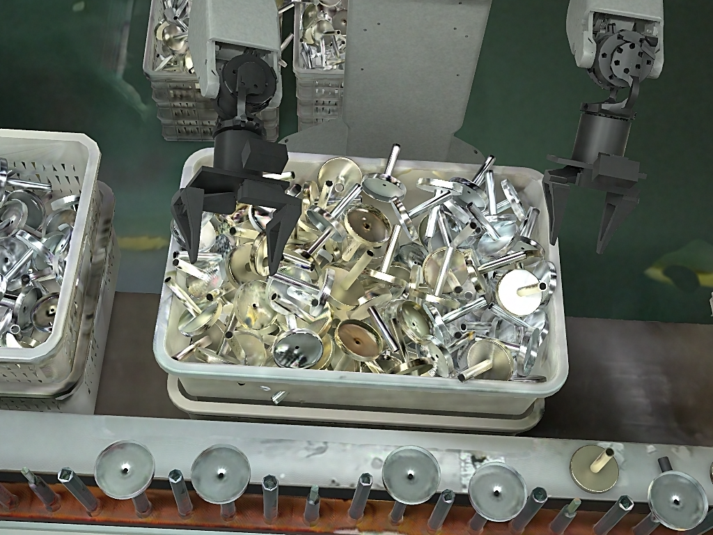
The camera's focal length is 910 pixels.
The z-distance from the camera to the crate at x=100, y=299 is 139 centimetres.
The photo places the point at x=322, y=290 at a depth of 114 centimetres.
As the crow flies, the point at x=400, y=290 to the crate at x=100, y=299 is 46 centimetres.
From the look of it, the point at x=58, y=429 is 120 centimetres from the camera.
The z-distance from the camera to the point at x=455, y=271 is 123 centimetres.
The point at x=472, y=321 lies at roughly 131 centimetres from the camera.
